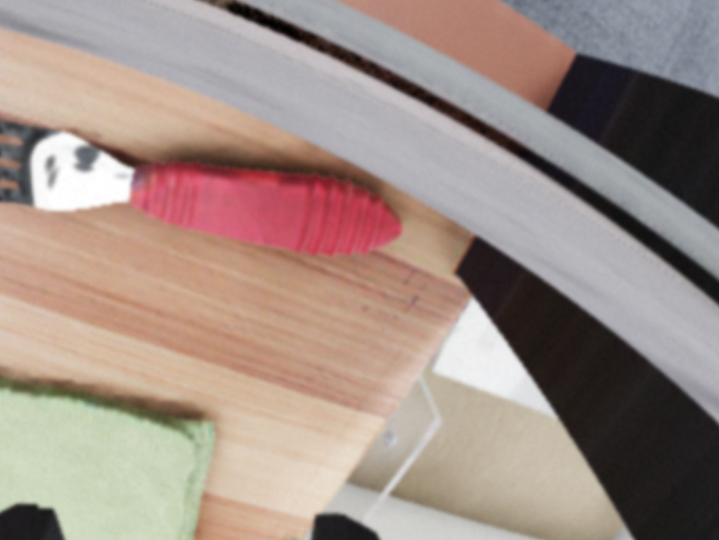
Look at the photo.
How much depth separates the toddler fork at pixel column 262, row 220 from the surface at column 604, row 528? Use inches. The surface at column 604, row 528 is 11.1 in farther back.
How much depth separates the surface at column 359, row 3 from the green napkin at pixel column 123, row 458? Use inches. The green napkin at pixel column 123, row 458 is 1.5 in farther back.
How much depth separates the surface at column 108, row 209 from the surface at column 403, row 342? Use inches. The surface at column 403, row 342 is 1.7 in farther back.
What distance is there between the surface at column 604, row 528 and the green napkin at pixel column 123, row 458? Use inches. approx 16.0 in
From where this photo was taken, how far away is the surface at column 91, row 380? Use inches. Close to 7.8 in.
dist the toddler fork at pixel column 262, row 220 to the surface at column 403, row 342? Use inches. It comes to 2.9 in.
